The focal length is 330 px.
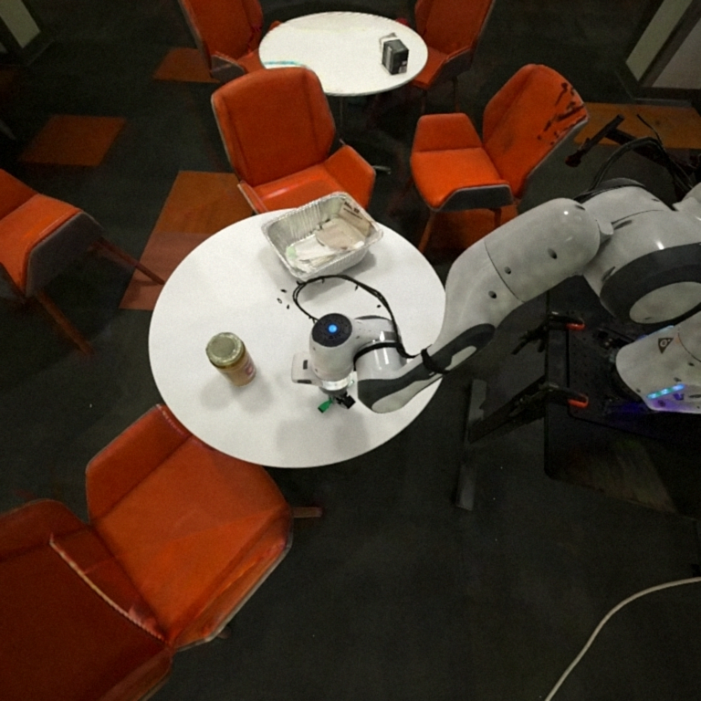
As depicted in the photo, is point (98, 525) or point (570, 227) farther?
point (98, 525)

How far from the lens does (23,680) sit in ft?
2.10

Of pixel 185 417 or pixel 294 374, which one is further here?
pixel 185 417

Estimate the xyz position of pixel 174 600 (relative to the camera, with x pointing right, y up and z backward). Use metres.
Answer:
(-0.489, -0.694, -0.918)

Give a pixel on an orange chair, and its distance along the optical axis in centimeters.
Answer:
(447, 168), 175.6 centimeters

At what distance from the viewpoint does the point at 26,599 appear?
2.454ft

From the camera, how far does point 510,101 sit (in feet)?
5.57

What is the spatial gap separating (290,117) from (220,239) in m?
0.90

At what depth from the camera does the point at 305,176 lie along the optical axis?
5.683 ft

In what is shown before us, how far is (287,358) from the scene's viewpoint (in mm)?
943

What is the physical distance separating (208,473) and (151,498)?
0.18m

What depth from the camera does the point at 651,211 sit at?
39.4 centimetres

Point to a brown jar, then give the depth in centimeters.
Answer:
(243, 377), 85.2 centimeters

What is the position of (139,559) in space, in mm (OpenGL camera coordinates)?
(-617, -609, -964)

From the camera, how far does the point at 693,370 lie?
0.63 metres

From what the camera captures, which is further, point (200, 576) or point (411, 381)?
point (200, 576)

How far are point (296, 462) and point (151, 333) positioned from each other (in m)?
0.57

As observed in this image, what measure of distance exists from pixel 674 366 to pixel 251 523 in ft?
3.66

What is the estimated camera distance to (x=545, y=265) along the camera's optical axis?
1.334 feet
